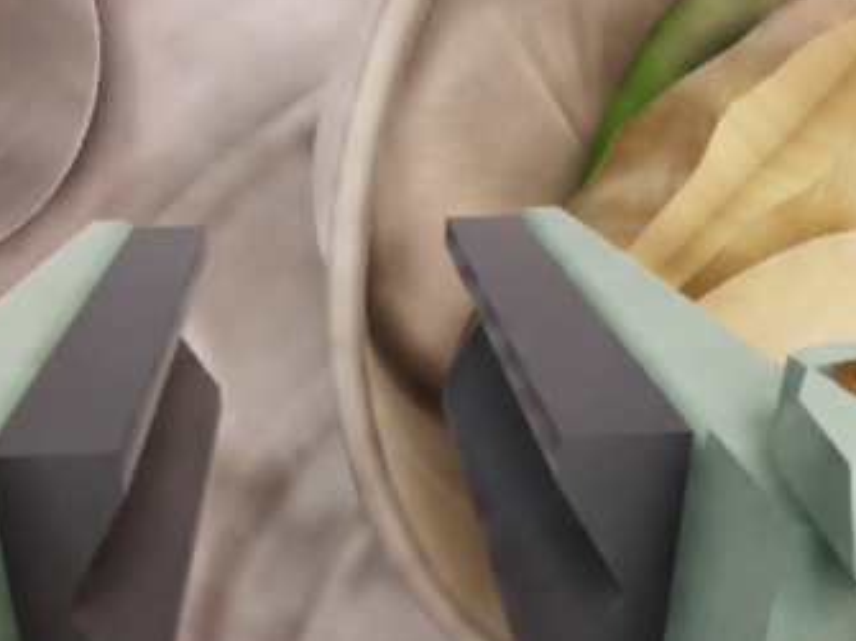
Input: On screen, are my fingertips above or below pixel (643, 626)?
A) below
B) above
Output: B
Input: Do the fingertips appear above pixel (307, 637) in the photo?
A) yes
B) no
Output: A
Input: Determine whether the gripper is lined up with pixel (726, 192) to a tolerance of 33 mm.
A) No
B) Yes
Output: A
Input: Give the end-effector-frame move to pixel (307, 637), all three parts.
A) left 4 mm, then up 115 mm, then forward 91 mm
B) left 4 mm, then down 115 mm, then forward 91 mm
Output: B
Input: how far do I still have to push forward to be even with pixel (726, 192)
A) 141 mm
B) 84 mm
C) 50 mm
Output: C
